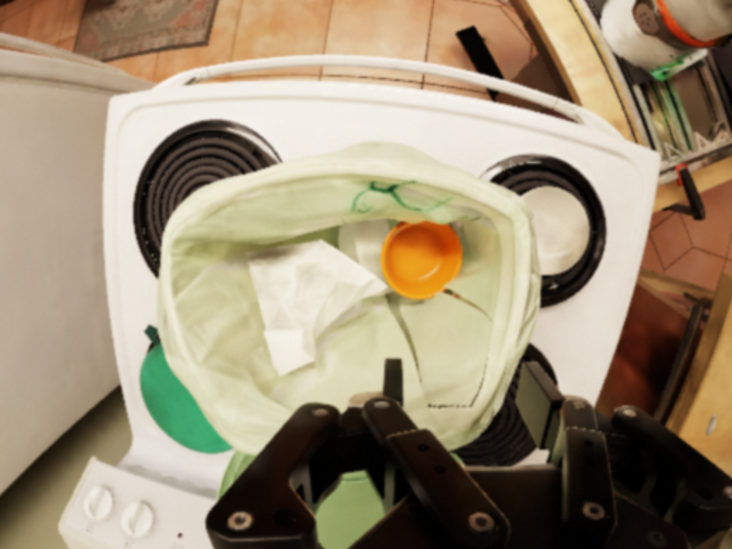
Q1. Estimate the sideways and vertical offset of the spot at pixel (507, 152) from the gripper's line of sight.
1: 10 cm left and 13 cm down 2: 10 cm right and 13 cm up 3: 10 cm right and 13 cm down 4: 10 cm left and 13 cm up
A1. 2

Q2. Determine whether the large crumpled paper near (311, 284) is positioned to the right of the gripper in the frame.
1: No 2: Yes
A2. 1

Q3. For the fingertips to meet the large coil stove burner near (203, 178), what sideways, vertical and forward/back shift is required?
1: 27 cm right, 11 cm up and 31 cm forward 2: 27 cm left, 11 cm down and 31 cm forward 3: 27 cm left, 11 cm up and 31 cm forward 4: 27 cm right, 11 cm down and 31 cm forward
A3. 3

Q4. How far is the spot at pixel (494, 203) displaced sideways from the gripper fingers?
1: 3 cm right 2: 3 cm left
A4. 1

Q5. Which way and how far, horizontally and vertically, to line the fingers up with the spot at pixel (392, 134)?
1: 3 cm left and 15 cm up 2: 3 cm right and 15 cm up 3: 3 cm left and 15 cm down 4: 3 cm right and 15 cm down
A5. 1

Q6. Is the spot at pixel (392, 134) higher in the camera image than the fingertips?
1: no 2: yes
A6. 2

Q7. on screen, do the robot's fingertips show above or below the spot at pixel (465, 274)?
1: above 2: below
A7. 2

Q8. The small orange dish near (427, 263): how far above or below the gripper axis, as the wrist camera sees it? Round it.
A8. 1 cm up

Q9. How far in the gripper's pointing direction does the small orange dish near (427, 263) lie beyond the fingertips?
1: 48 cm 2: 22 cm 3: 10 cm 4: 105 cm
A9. 2

